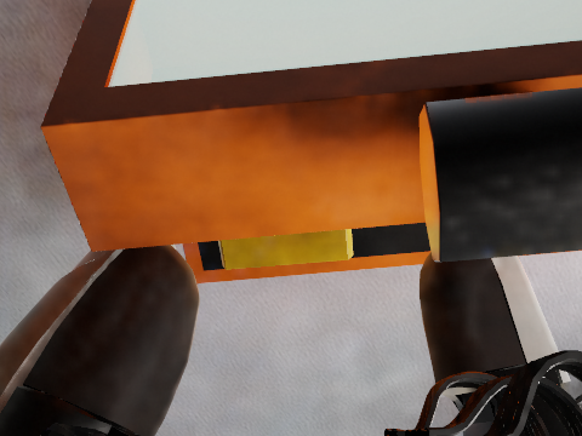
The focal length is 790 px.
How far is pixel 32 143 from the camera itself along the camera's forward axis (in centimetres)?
21.8

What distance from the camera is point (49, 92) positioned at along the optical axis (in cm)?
21.0

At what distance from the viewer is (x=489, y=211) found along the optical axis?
91 mm

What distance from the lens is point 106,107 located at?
0.117 metres

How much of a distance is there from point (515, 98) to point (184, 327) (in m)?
0.075

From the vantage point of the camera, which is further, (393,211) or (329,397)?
(329,397)

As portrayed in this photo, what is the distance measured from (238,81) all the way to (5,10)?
0.108 m

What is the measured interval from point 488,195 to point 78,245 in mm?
167

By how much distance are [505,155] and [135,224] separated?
0.206ft

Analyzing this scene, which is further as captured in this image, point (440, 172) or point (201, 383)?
point (201, 383)

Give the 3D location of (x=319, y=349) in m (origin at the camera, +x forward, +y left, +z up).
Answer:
(0.251, -0.009, -0.042)

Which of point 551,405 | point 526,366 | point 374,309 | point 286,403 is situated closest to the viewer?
point 526,366

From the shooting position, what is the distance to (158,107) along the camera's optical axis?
0.115 metres

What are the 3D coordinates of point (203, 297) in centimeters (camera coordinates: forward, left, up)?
(24.2, 2.7, -2.4)

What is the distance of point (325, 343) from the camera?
0.250m

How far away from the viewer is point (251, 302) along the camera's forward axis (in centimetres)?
24.3

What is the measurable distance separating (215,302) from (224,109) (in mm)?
137

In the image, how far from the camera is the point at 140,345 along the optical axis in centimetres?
13.4

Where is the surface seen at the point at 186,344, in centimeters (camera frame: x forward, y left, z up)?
(14.5, 1.9, -2.3)

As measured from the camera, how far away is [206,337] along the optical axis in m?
0.250

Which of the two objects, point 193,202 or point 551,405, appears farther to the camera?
point 193,202

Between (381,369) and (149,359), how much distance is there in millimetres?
133

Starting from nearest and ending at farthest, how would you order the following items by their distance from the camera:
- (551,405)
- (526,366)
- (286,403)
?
(526,366) → (551,405) → (286,403)
